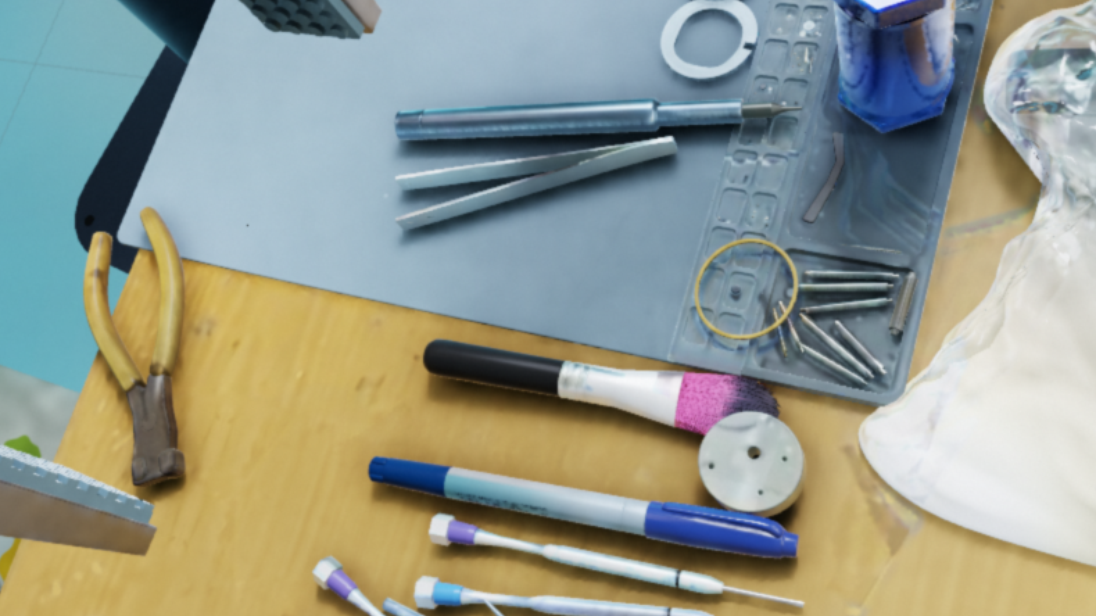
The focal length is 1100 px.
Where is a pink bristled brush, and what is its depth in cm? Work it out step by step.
Pixel: (648, 398)
Endpoints: (424, 368), (779, 413)
Size in the image = √((779 − 424)² + (413 − 368)²) = 358 px
True size ≈ 11.2 cm
Distance = focal length × true size / size in the image = 1100 × 11.2 / 358 = 34.4 cm
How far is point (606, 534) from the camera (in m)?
0.34
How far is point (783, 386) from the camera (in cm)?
32.9
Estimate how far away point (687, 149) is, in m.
0.37
